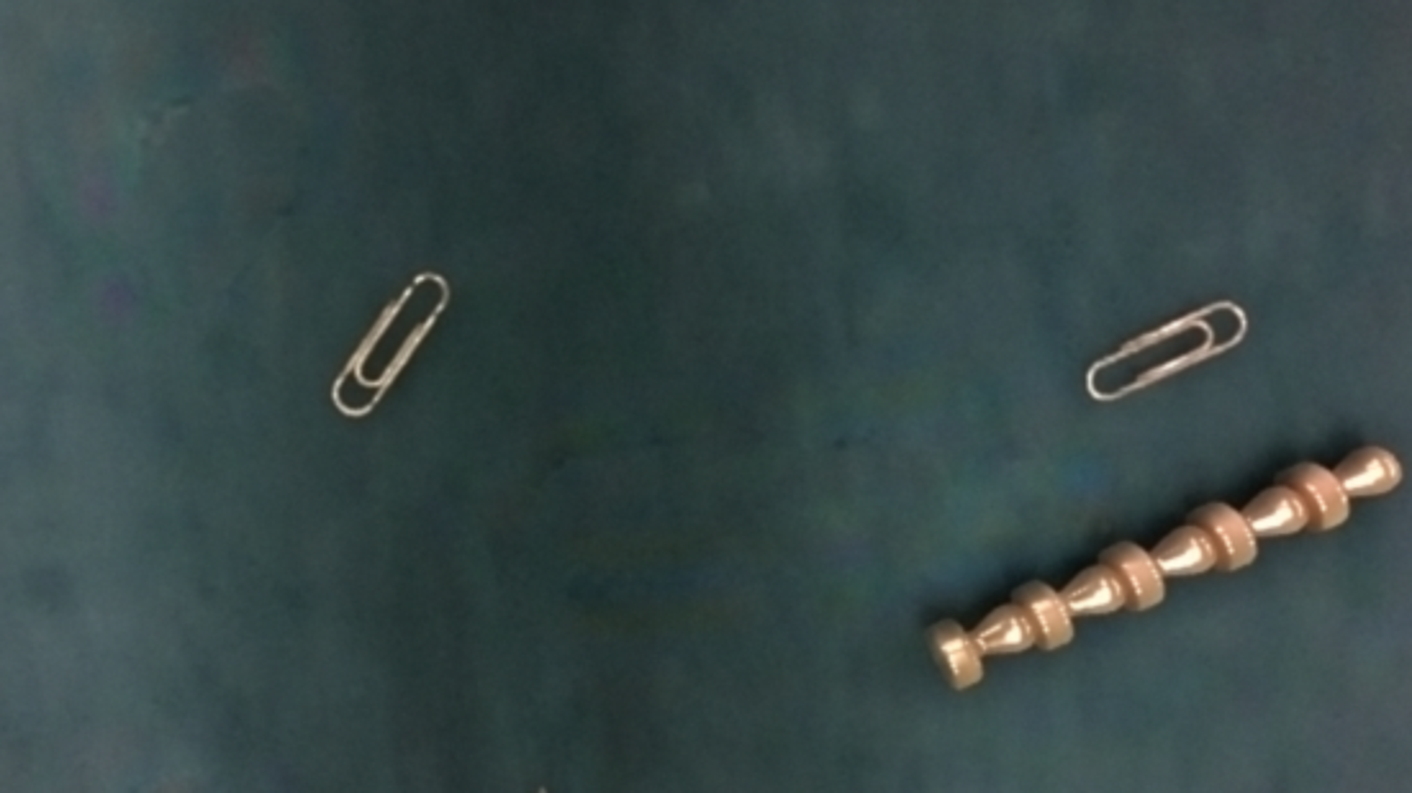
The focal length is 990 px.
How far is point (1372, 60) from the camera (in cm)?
16.5
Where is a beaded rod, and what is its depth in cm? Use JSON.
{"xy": [1323, 491], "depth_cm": 15.9}
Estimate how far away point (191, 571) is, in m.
0.173
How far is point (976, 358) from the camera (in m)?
0.169
